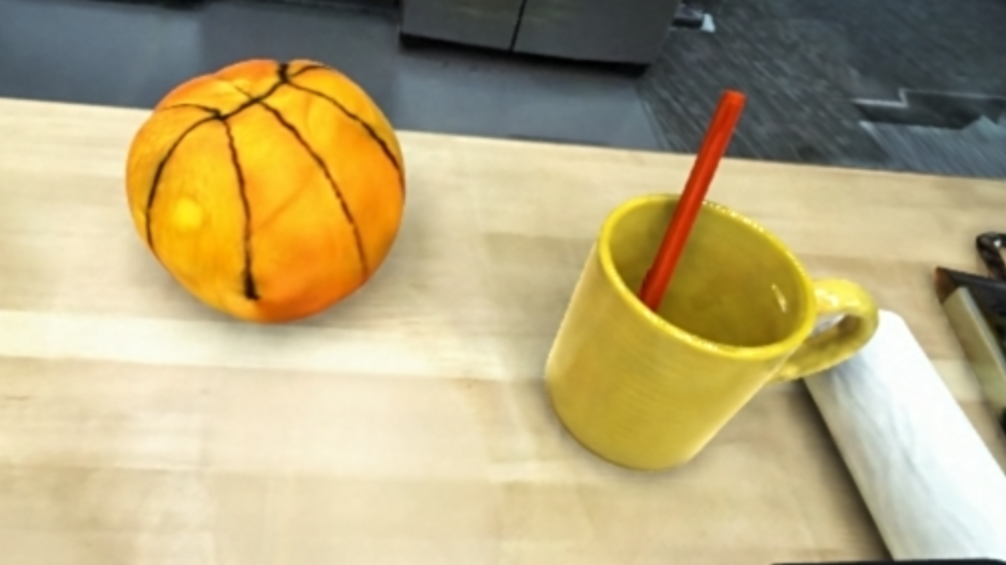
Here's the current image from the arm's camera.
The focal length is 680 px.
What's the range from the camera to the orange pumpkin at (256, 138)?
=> ~29 cm
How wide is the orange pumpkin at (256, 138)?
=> ~13 cm
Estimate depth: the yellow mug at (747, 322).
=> ~31 cm
